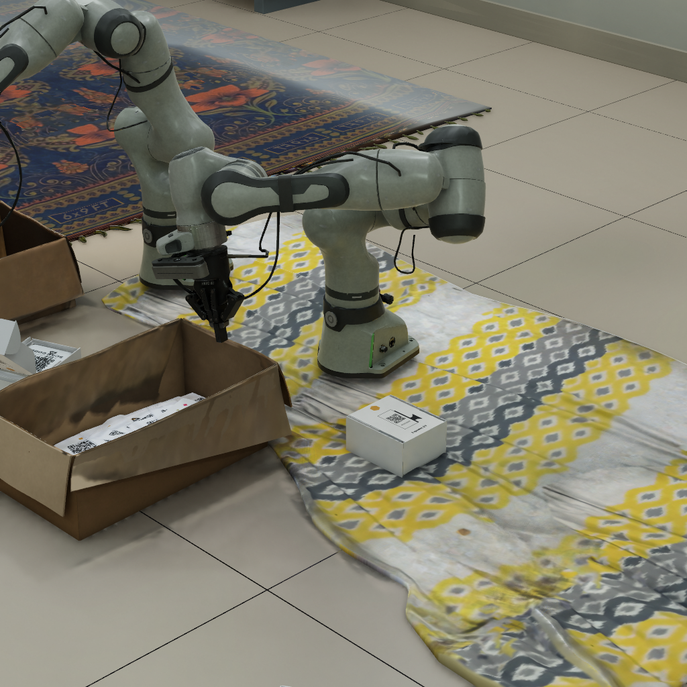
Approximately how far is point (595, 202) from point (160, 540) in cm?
187.8

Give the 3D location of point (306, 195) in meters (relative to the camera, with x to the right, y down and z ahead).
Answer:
(-0.066, -0.261, 2.926)

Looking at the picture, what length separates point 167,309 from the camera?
3745mm

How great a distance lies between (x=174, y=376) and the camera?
131.06 inches

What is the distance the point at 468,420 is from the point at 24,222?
1.178m

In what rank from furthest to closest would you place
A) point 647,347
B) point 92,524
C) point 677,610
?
point 647,347
point 92,524
point 677,610

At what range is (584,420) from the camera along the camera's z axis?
329.2 cm

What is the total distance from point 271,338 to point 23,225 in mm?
658

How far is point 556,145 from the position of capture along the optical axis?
4.744 metres

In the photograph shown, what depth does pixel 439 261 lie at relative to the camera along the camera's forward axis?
157.56 inches

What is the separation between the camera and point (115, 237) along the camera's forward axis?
4.126 m

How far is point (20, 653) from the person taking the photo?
103.38 inches

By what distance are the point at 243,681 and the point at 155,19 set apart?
1566 mm

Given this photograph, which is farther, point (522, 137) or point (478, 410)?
point (522, 137)

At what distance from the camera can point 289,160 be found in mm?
4609

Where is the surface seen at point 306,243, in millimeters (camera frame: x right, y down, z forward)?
(-92, -245, 4087)

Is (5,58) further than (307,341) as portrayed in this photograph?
No
